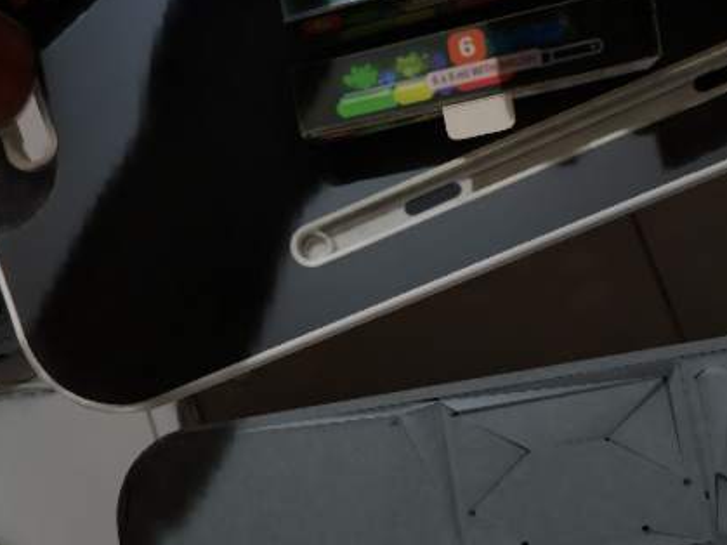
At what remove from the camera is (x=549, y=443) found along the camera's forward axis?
1.630 feet

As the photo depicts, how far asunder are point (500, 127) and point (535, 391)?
0.449 feet

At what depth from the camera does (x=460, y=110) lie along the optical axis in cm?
46.9

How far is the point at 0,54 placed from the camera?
51.1 cm

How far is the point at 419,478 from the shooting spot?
0.507 metres

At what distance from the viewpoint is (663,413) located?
492 mm

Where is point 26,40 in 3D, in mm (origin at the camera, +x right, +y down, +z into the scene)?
(-189, -130, 544)

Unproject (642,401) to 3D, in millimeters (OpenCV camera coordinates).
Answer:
(141, 66, 493)

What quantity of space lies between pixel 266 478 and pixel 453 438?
103 millimetres

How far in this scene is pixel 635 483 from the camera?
1.600 feet

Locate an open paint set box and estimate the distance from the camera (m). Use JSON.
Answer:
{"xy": [391, 91], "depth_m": 0.470}

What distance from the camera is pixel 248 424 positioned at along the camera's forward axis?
0.523m

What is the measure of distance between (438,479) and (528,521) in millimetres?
50

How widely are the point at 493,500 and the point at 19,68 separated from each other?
344 millimetres

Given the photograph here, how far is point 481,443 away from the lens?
50.4 centimetres
